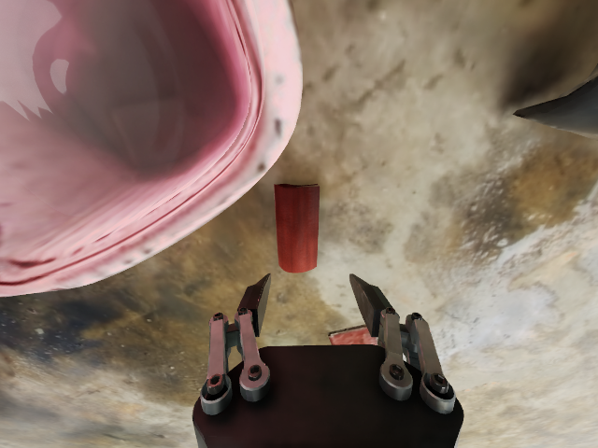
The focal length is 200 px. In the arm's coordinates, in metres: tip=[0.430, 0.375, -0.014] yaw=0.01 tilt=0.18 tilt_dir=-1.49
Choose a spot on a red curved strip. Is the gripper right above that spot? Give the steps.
Red curved strip: pixel (289, 224)
Going straight down, the gripper lands at: (308, 253)
Error right in the picture ≈ -0.020 m
Error up in the picture ≈ 0.035 m
Picture right, in the arm's axes = (cos(yaw), sin(yaw)) = (cos(0.01), sin(0.01)) = (1.000, 0.010)
Picture up, in the arm's axes = (-sin(yaw), cos(yaw)) = (-0.010, 1.000)
Move = error right · picture right + error up · picture up = -0.020 · (1.000, 0.010) + 0.035 · (-0.010, 1.000) = (-0.020, 0.035) m
Goal = tip + move = (0.430, 0.375) + (-0.020, 0.035) = (0.410, 0.410) m
Length of the move = √((-0.020)² + 0.035²) = 0.040 m
Lined up (within 0.02 m)? 0.040 ≥ 0.02, so no
